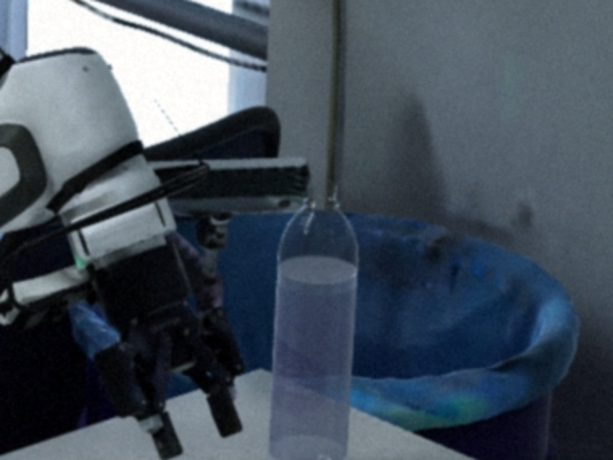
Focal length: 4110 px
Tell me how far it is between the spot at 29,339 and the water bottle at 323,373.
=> about 0.78m
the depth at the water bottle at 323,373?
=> about 3.70m
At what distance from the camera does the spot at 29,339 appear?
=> about 4.41m
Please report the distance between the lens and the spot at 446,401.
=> about 4.09m
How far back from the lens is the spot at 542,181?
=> about 4.52m
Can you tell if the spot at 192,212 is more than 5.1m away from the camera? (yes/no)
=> no
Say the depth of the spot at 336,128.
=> about 4.72m
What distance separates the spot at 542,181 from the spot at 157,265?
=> about 1.23m
